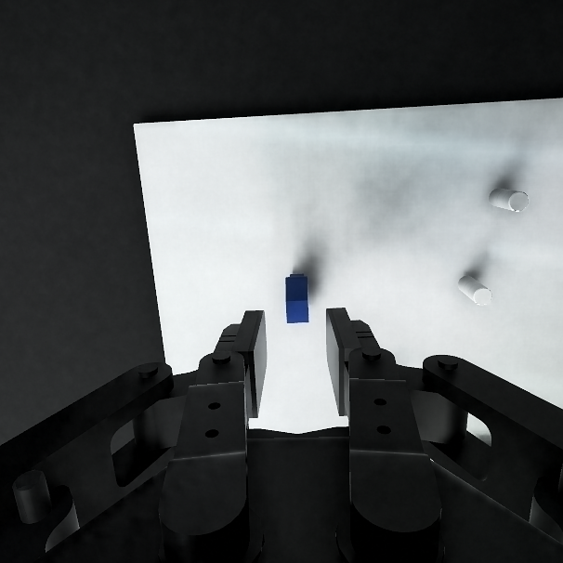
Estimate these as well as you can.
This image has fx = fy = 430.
Q1. which one closer to camera, the spot at pixel [134, 39] or the spot at pixel [557, 411]?
A1. The spot at pixel [557, 411]

Q2. Need depth of the small blue block at pixel [297, 308] from the camera.
A2. 6.9 inches

Q3. Which is the more distant of the spot at pixel [544, 61] and the spot at pixel [157, 368]?
A3. The spot at pixel [544, 61]

Q4. Along the viewing direction, how far away is the spot at pixel [473, 232]?
A4. 7.5 inches

Q5. Does the camera see the spot at pixel [301, 525] from a shorter distance than the spot at pixel [304, 303]? Write 1 for yes and 0 for no.
A5. 1

